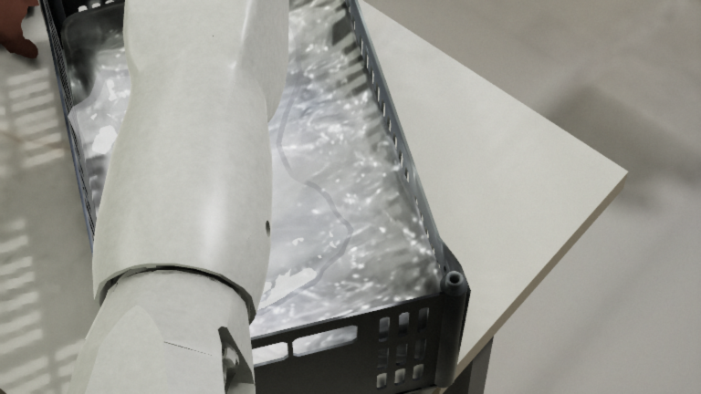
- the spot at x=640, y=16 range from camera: 2.64 m
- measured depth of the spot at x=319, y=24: 1.34 m
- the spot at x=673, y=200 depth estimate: 2.43 m
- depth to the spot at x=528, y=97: 2.54 m
